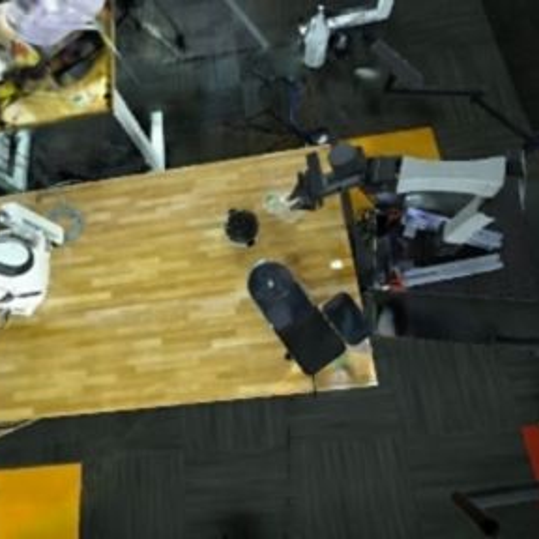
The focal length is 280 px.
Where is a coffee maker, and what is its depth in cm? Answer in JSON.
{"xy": [279, 302], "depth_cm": 69.8}
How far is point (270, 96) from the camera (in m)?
2.07
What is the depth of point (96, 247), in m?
1.12
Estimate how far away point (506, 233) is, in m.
0.96
